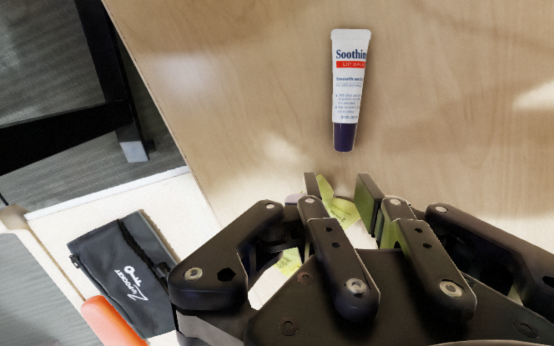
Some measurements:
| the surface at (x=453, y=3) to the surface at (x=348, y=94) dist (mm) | 92 |
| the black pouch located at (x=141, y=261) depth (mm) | 338 |
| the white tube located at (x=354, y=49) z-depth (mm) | 180 |
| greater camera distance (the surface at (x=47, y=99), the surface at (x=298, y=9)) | surface at (x=47, y=99) |
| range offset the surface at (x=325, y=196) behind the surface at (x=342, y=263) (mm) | 131 |
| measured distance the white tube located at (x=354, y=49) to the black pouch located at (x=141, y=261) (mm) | 333 |
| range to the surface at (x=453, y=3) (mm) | 172 |
